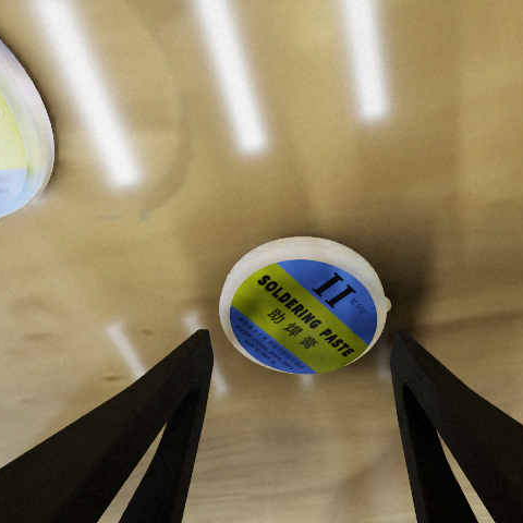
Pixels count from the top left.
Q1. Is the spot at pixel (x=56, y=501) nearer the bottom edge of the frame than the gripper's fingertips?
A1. Yes.

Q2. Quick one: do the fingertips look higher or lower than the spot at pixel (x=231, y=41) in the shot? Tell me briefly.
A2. The fingertips are lower in the shot.

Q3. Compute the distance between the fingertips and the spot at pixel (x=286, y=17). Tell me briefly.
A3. The spot at pixel (x=286, y=17) is 9 centimeters away.

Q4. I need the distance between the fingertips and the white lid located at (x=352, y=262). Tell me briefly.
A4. About 3 centimeters straight-line.

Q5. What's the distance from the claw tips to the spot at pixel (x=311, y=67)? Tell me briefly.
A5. It's 8 centimeters.

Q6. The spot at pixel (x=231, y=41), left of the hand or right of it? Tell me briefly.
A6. Going by the photo, left.

